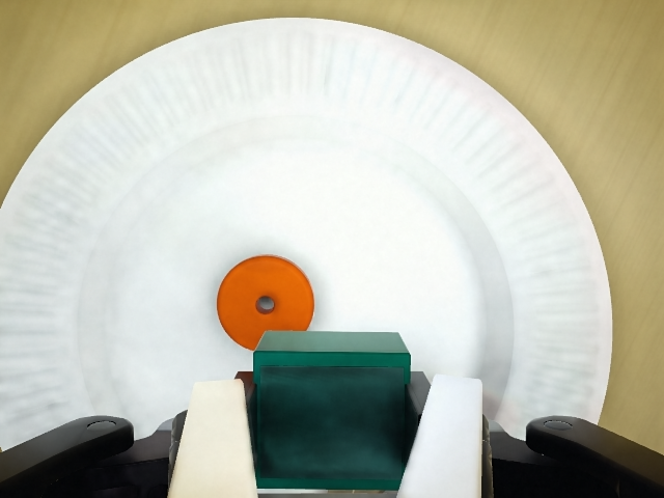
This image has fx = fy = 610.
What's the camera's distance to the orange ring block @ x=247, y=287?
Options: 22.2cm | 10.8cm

22.2cm

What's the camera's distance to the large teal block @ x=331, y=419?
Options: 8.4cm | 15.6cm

15.6cm

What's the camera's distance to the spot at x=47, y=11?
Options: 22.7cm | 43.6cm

22.7cm

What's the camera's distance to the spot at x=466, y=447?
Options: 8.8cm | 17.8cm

8.8cm

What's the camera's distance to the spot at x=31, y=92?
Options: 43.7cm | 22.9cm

22.9cm

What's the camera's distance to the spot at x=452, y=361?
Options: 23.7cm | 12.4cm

23.7cm

